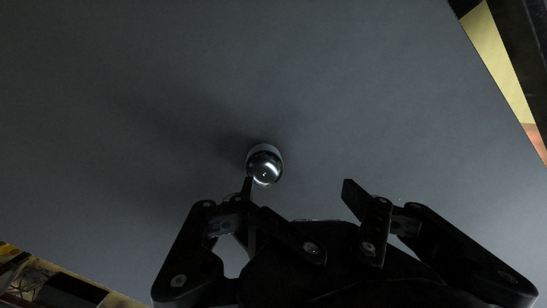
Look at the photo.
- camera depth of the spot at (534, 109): 277 millimetres
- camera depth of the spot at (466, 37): 223 millimetres
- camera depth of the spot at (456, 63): 232 millimetres
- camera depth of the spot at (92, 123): 225 millimetres
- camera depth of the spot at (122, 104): 220 millimetres
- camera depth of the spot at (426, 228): 108 millimetres
